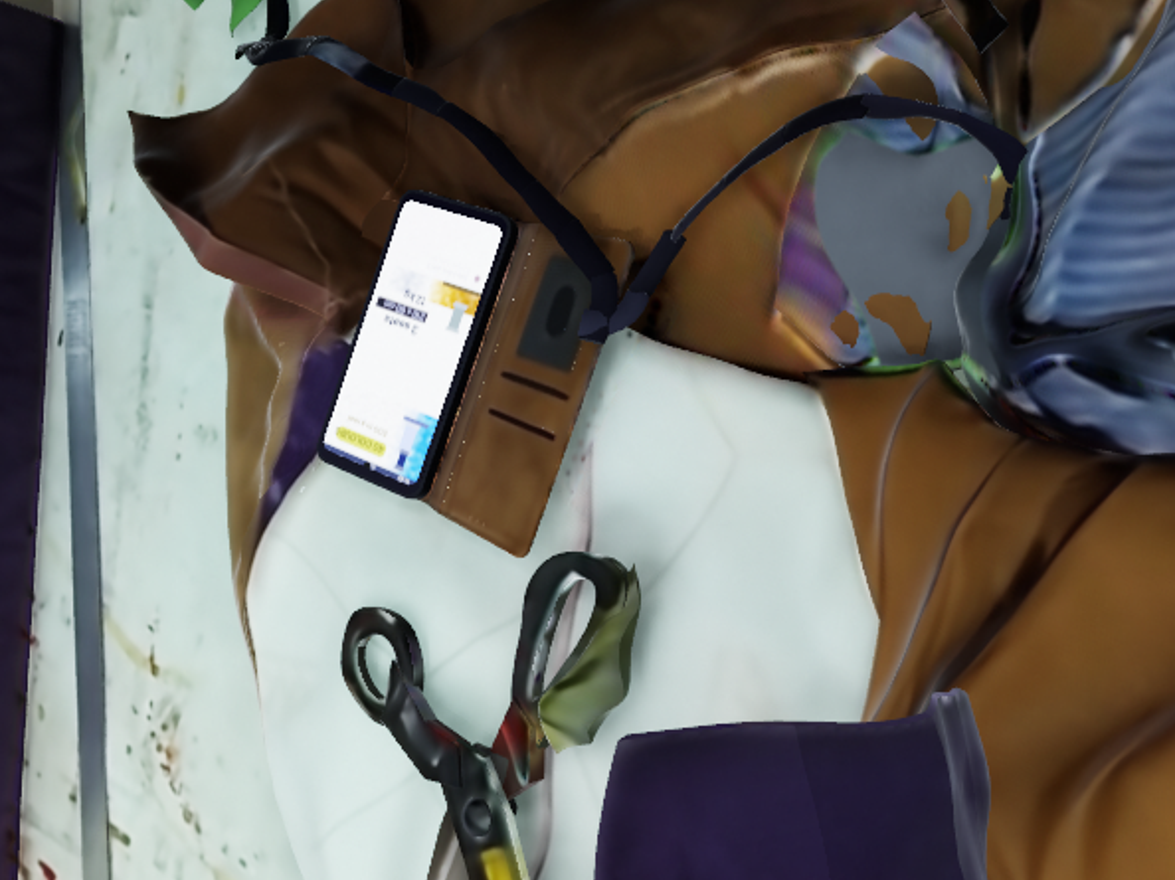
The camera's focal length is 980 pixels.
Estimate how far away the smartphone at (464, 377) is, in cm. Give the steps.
Real span ~ 16.3 cm
Edges: (423, 502), (518, 221)
Span in pixels = sqrt((518 - 423)**2 + (502 - 221)**2) = 297 px
Depth = focal length * real span / span in pixels = 980 * 16.3 / 297 = 53.8 cm
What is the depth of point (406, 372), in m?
0.550
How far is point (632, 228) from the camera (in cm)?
48.3
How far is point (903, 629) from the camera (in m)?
0.370
